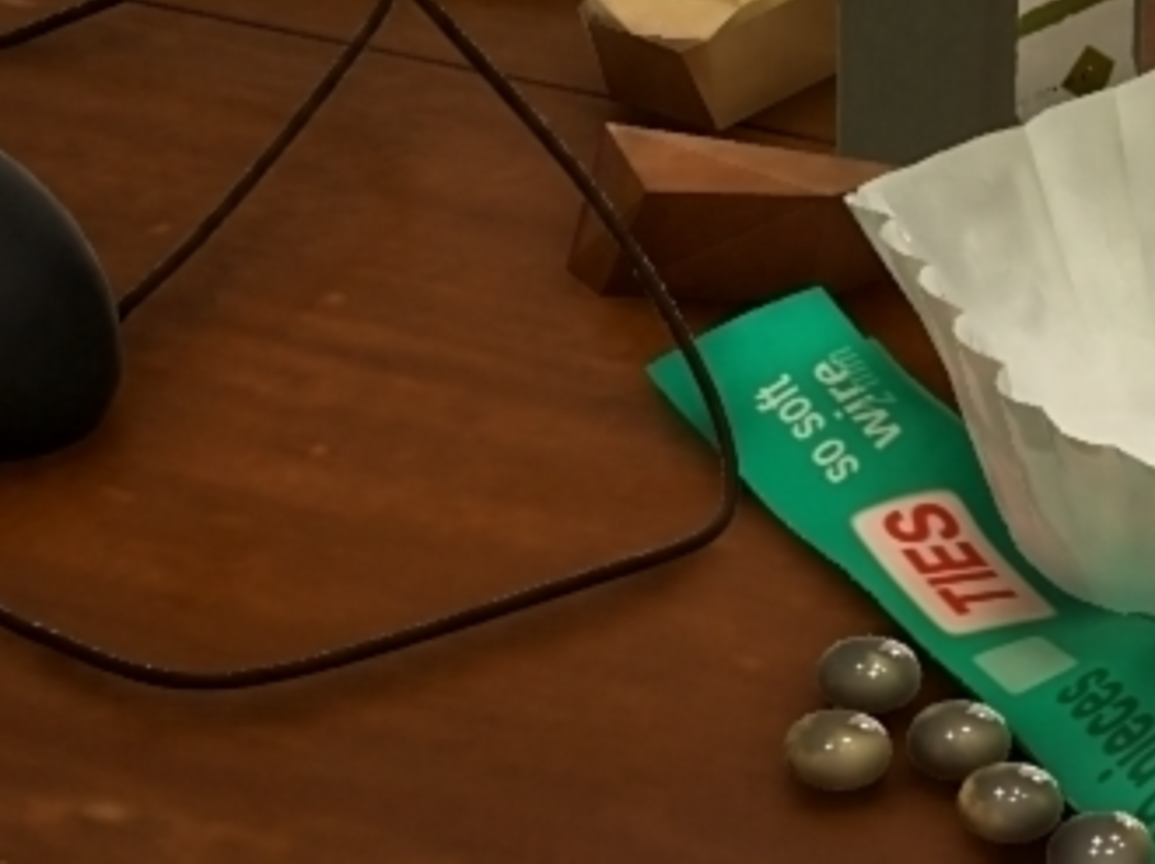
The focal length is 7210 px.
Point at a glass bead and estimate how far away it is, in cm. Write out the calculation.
Position in the image: (838, 673)
Edge pixels: (816, 675), (920, 675)
Size in the image = 920 - 816 = 104 px
Actual size ≈ 1.7 cm
Depth = focal length × actual size / size in the image = 7210 × 1.7 / 104 = 117.9 cm
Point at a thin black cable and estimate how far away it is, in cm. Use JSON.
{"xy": [726, 508], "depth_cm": 121.5}
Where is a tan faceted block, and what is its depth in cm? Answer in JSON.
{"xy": [694, 57], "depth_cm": 132.9}
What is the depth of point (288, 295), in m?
1.280
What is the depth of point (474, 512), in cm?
121.4
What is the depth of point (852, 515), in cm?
120.6
